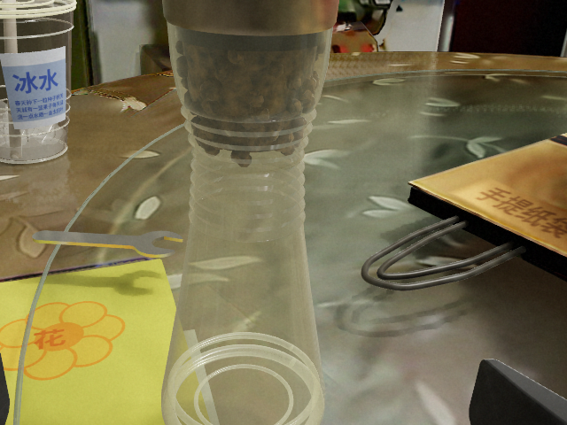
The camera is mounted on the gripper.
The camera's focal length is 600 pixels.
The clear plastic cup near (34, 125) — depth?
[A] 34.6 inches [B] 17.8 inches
[B]

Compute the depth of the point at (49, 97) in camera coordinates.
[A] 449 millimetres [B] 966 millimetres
[A]

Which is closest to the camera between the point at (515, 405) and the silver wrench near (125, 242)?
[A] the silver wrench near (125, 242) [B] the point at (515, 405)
[B]

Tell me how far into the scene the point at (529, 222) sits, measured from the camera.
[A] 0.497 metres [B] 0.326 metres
[B]

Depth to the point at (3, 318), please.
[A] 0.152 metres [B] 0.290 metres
[B]

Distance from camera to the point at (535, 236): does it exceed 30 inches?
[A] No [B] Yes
[A]

